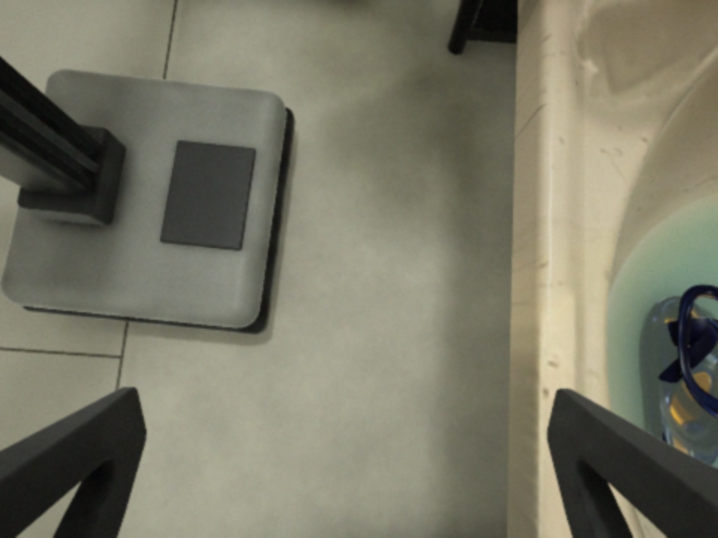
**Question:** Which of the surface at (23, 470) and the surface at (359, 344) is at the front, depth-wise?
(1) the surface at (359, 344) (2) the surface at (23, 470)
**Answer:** (2) the surface at (23, 470)

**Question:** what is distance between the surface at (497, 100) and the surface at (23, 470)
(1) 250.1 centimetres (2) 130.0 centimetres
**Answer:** (2) 130.0 centimetres

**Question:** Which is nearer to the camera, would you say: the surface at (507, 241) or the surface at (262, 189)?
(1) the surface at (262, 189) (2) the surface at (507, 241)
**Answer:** (1) the surface at (262, 189)

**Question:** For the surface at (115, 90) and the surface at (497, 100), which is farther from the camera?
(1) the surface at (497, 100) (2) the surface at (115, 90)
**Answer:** (1) the surface at (497, 100)

